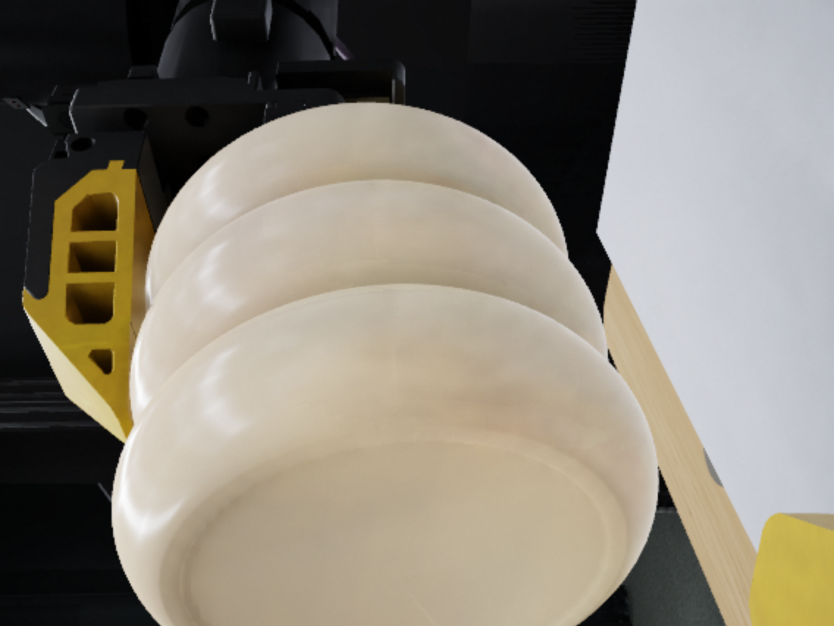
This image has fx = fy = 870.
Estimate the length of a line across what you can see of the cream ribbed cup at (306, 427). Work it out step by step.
Actual size ≈ 9.8 cm
Edge pixels: (111, 513), (594, 302)
Size in the image = sqrt((594 - 111)^2 + (513 - 302)^2) = 527 px
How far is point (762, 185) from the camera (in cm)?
43.6
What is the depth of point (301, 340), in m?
0.13
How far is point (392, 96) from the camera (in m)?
0.23
